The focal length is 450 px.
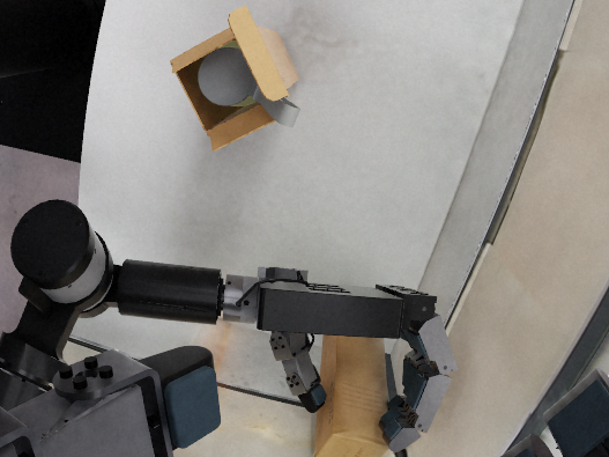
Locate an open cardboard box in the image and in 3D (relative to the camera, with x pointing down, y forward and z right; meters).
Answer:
(261, 49), at (-0.105, 0.253, -0.027)

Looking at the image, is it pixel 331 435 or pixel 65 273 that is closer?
pixel 65 273

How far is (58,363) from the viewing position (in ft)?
0.99

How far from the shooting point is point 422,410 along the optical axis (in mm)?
373

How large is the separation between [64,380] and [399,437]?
0.34 m

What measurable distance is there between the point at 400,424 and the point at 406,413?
0.03 metres

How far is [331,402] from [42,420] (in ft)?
1.30

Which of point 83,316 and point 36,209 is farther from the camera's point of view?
point 83,316

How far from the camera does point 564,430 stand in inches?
4.44

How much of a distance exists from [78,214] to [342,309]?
0.718ft

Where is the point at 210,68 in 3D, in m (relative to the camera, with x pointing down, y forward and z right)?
(-0.121, 0.326, -0.073)

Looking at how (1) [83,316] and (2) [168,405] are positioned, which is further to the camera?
(1) [83,316]

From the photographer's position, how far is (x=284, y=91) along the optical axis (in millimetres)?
264

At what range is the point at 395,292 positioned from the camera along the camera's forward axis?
0.40 meters

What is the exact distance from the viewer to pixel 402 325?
373 millimetres

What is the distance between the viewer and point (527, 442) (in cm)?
12.5

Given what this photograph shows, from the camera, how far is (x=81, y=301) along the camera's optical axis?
1.083 feet

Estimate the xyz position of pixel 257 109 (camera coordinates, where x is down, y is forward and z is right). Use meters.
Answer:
(-0.087, 0.325, -0.036)
